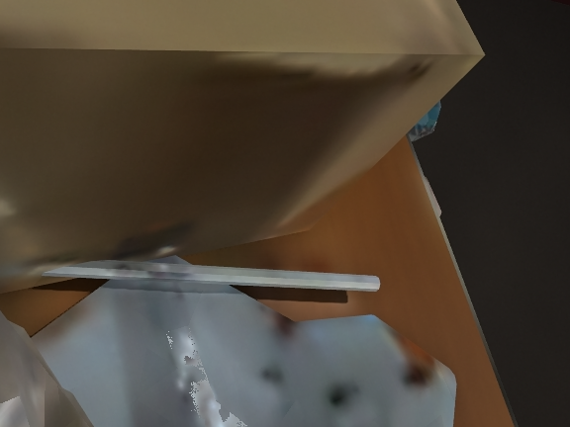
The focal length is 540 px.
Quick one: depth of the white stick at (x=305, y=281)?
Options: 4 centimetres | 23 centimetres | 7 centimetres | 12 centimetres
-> 23 centimetres
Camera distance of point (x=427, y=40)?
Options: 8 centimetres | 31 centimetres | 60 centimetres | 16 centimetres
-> 16 centimetres
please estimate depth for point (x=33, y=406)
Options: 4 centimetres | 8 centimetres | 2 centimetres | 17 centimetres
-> 8 centimetres
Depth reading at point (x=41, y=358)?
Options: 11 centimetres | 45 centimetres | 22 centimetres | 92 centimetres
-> 11 centimetres
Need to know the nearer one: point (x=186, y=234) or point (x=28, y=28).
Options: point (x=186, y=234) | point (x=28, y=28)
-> point (x=28, y=28)
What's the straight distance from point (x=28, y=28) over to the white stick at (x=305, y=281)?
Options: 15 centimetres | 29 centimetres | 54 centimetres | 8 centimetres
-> 15 centimetres
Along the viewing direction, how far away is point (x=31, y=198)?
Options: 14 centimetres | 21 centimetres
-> 14 centimetres
